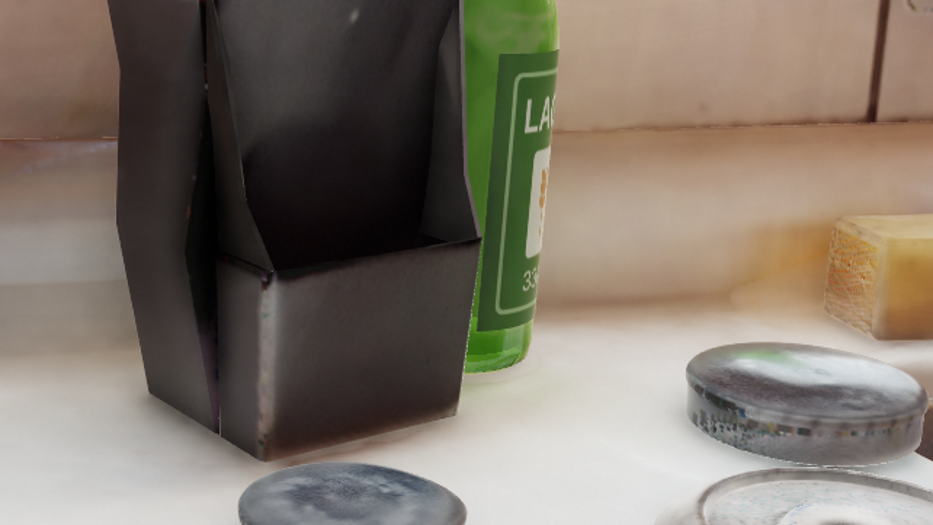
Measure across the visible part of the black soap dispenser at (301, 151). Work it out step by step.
True size ~ 12.2 cm
Endpoints: (116, 165), (467, 139)
Size in pixels = sqrt((467 - 116)**2 + (165 - 139)**2) = 352 px
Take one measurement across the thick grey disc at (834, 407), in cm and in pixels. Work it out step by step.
True size ~ 7.8 cm
Endpoints: (687, 389), (924, 419)
Size in pixels = sqrt((924 - 687)**2 + (419 - 389)**2) = 239 px
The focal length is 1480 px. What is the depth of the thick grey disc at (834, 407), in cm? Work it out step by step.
Depth = focal length * true size / size in pixels = 1480 * 7.8 / 239 = 48.3 cm
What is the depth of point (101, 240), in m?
0.588
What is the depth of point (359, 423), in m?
0.495
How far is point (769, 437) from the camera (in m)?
0.491
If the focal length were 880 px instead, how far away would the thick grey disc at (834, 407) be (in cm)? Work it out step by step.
Depth = focal length * true size / size in pixels = 880 * 7.8 / 239 = 28.7 cm
